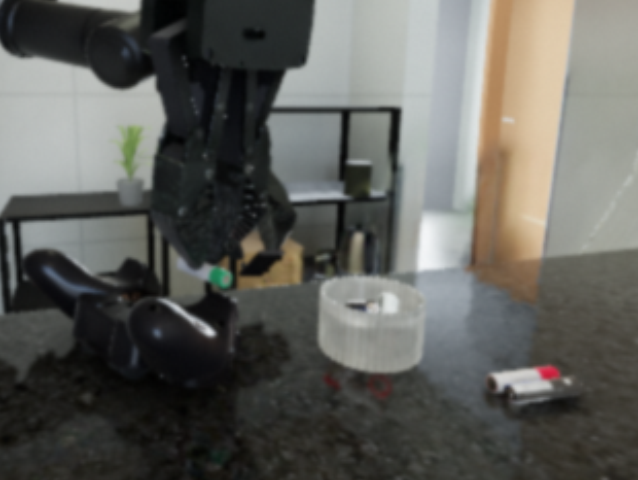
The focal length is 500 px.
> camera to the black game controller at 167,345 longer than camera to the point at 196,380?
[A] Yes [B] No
[B] No
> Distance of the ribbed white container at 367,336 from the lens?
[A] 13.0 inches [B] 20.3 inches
[A] 13.0 inches
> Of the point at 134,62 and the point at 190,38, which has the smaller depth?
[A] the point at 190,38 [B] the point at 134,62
[A] the point at 190,38
